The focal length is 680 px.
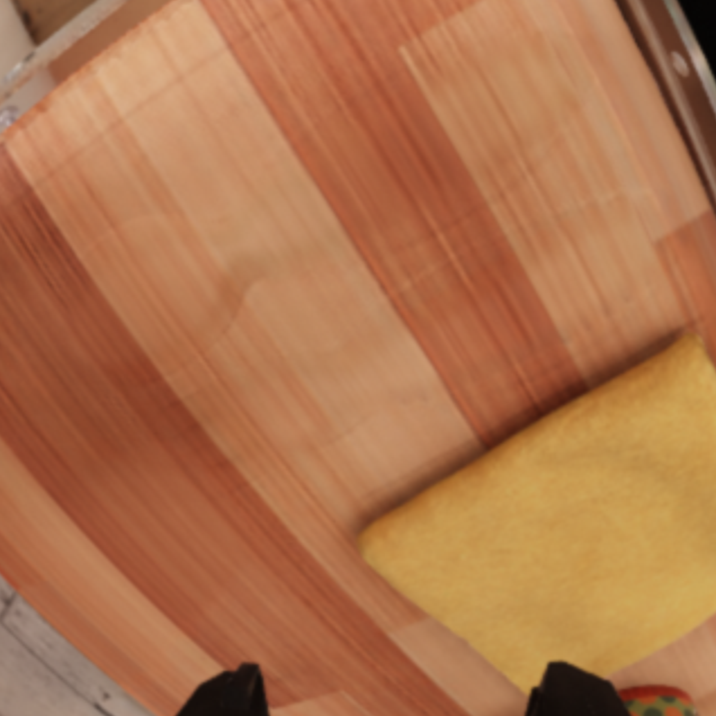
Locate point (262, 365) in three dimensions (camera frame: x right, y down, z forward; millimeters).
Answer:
(-23, 2, 165)

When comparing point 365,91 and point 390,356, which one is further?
point 390,356

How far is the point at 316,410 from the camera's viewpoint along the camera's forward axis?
170mm

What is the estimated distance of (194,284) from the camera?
0.511 feet

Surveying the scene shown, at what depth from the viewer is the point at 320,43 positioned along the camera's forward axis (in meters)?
0.13

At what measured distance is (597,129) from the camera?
13.5 cm

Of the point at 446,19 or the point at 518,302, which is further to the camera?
the point at 518,302

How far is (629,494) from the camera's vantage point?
166 mm

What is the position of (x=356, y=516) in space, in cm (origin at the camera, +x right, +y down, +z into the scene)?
(-0.1, 4.4, 18.4)

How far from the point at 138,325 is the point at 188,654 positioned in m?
0.12

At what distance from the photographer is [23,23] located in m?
0.22

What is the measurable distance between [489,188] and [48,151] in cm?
10.2

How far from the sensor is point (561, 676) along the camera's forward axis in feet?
0.30

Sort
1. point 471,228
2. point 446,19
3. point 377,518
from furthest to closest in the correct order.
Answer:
point 377,518 > point 471,228 > point 446,19

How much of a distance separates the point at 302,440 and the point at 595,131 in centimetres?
10.3

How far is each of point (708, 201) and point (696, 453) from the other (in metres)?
0.06

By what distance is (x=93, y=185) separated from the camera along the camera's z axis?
14.6cm

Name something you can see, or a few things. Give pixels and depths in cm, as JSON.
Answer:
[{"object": "yellow napkin", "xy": [645, 494], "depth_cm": 16.5}]
